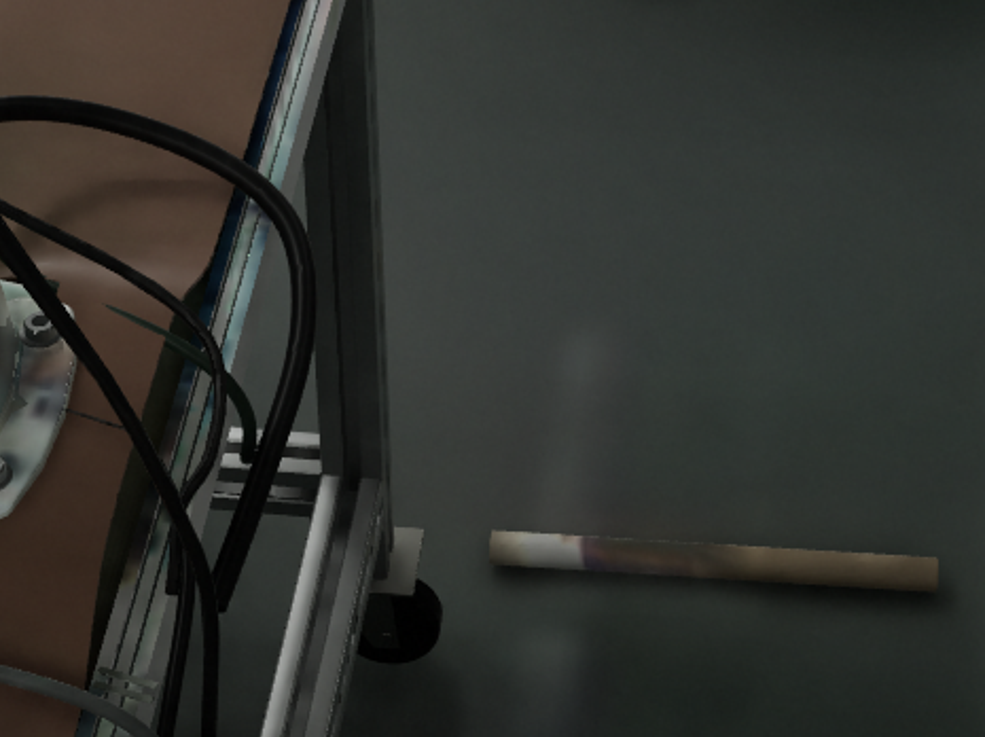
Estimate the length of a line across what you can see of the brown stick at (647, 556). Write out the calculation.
Real size ≈ 30.8 cm
Endpoints: (489, 547), (938, 575)
Apparent size = sqrt((938 - 489)^2 + (575 - 547)^2) = 450 px
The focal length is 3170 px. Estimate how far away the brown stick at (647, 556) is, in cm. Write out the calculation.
Distance from the camera = focal length * real size / apparent size = 3170 * 30.8 / 450 = 217.0 cm
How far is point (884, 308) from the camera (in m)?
2.417
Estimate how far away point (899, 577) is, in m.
2.168
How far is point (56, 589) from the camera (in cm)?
111.7
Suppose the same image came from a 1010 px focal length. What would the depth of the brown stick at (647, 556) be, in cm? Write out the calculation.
Distance from the camera = focal length * real size / apparent size = 1010 * 30.8 / 450 = 69.1 cm
